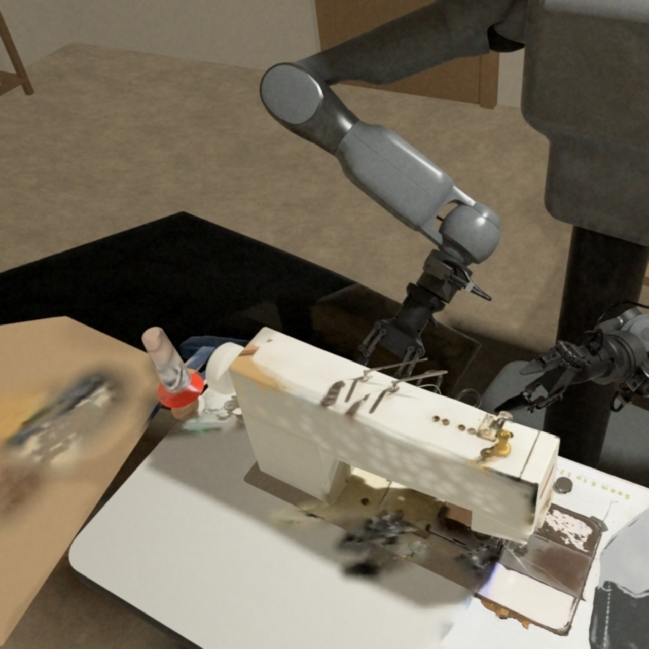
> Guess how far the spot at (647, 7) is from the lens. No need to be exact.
The spot at (647, 7) sits about 86 cm away.
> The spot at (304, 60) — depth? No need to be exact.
The spot at (304, 60) sits about 111 cm away.
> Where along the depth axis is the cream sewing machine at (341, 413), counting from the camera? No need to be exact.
The cream sewing machine at (341, 413) sits about 91 cm away.
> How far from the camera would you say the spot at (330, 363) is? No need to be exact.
About 97 cm.
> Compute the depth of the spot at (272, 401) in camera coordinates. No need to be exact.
Maybe 98 cm.
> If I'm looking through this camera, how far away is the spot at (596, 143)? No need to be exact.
Maybe 101 cm.
